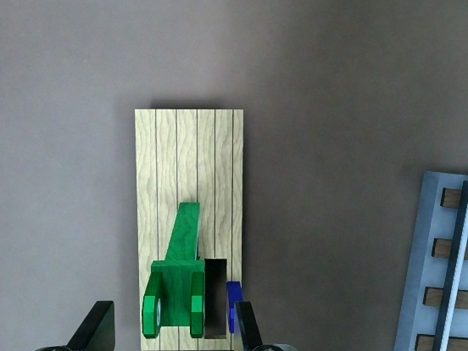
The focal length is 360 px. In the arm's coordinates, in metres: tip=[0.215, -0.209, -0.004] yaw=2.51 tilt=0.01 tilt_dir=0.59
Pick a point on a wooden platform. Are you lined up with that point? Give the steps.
Wooden platform: at (179, 174)
Where the gripper would land: (179, 295)
Error right in the image ≈ -0.010 m
Error up in the image ≈ 0.049 m
Image right, in the arm's axes = (cos(yaw), sin(yaw)) = (cos(2.51), sin(2.51)) = (-0.807, 0.590)
Image up, in the arm's axes = (-sin(yaw), cos(yaw)) = (-0.590, -0.807)
Move = error right × image right + error up × image up = -0.010 × (-0.807, 0.590) + 0.049 × (-0.590, -0.807) = (-0.021, -0.045) m
Goal = tip + move = (0.215, -0.209) + (-0.021, -0.045) = (0.194, -0.254) m
Distance to move = √((-0.021)² + (-0.045)²) = 0.050 m
Lined up (within 0.02 m)? 0.050 ≥ 0.02, so no
